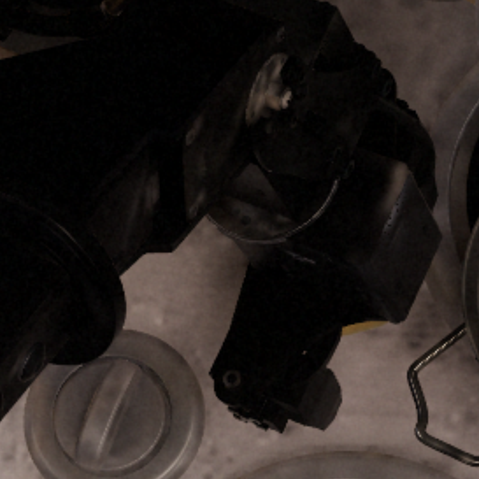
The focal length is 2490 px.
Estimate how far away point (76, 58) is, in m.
0.550
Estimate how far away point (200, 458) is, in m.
0.744
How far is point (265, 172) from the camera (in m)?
0.593
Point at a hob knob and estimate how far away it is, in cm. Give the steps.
Pixel: (107, 402)
Edge pixels: (68, 461), (152, 377)
Size in the image = √((152 - 68)² + (461 - 377)²) = 119 px
Real size ≈ 3.5 cm
Distance = focal length × real size / size in the image = 2490 × 3.5 / 119 = 73.2 cm
